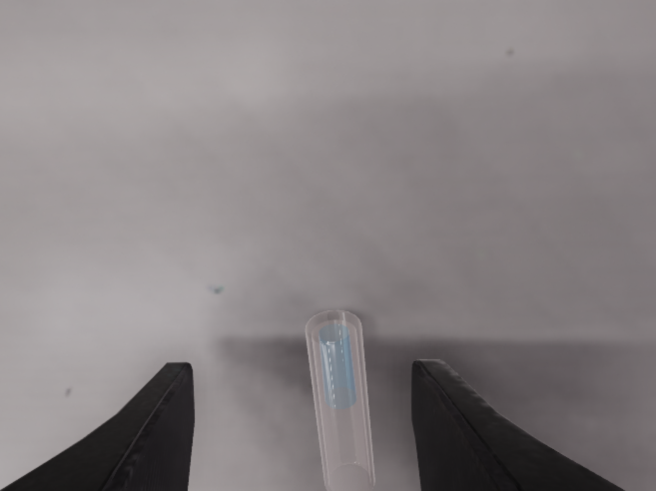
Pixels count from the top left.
(1) What's the straight-line gap from fingertip to the spot at pixel 568,361? Roughly is fine. Tell me briefly.
Solution: Close to 0.06 metres.
(2) does the spot at pixel 485,331 fall within 0.059 metres of gripper tips
Write 1 for yes and 0 for no.
Solution: 1
(3) Give the sideways, vertical and forward/back distances from the fingertips to the spot at pixel 361,276. Roughly is fine. Reply in plain English.
Solution: 0.01 metres to the right, 0.03 metres up and 0.01 metres forward to reach the spot at pixel 361,276.
